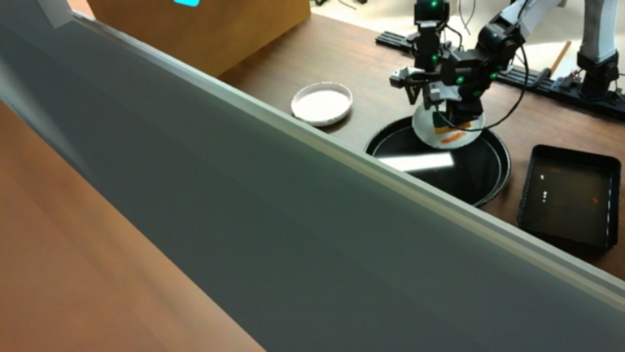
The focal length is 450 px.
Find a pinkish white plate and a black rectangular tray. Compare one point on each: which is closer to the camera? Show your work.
Pinkish white plate: pixel (318, 105), depth ≈ 138.0 cm
Black rectangular tray: pixel (578, 184), depth ≈ 103.1 cm
Comparison: 103.1 < 138.0
Closer: black rectangular tray
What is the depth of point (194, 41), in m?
1.468
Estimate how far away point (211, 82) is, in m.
0.860
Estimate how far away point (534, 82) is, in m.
1.268
